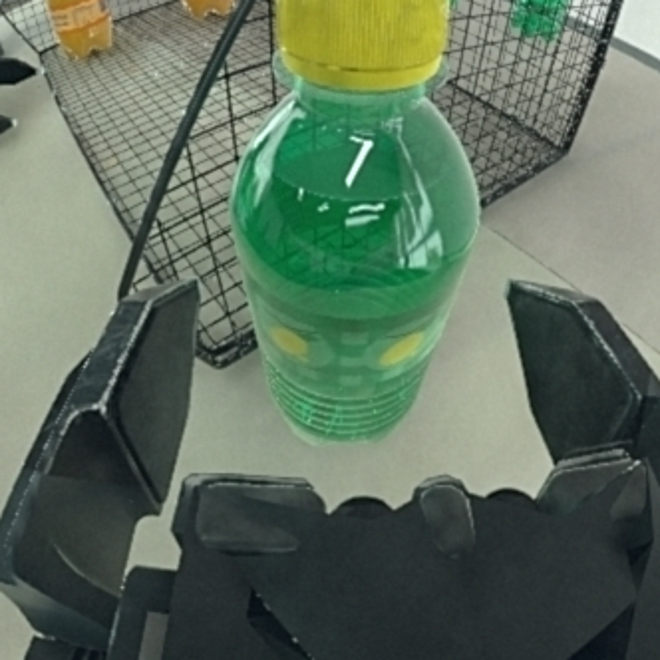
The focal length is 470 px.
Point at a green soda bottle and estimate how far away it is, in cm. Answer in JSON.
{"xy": [329, 193], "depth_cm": 8.1}
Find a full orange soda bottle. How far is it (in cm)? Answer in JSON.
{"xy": [88, 26], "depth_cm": 38.4}
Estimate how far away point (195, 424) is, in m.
0.185
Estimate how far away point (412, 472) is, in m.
0.171
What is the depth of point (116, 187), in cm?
27.0
